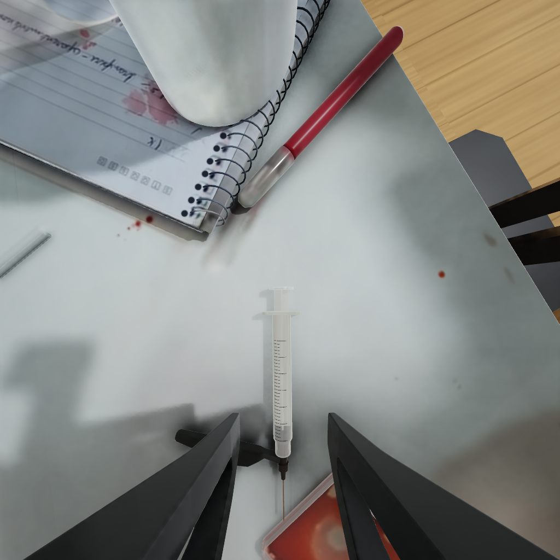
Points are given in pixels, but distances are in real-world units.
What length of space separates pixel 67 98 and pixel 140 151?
0.053 m

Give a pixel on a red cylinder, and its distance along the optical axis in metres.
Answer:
(348, 87), 0.131 metres

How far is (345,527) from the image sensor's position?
6.8 cm

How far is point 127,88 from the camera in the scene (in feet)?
0.421

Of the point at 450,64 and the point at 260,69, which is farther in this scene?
the point at 450,64

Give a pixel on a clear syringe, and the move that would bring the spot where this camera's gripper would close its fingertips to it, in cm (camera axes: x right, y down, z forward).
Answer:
(281, 322), offset (-0.1, -3.7, 3.1)

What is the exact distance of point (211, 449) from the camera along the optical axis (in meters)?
0.060

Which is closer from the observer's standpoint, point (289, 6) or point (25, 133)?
point (289, 6)

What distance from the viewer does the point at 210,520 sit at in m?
0.065

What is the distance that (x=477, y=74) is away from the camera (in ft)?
3.195

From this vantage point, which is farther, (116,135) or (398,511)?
(116,135)

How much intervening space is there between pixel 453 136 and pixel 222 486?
4.425 ft

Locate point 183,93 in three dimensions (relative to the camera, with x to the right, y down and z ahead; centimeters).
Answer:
(-4.6, -8.8, 10.6)

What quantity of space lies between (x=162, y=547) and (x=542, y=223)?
1.076 metres

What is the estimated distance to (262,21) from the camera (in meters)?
0.087

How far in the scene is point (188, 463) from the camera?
0.174 feet

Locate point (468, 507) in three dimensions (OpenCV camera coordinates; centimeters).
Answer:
(3.3, 4.0, 3.9)

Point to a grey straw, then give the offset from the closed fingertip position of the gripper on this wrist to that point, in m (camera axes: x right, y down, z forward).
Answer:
[6,267], offset (-0.162, -0.068, 0.040)

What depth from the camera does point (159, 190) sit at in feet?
0.408

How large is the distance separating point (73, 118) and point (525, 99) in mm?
1605
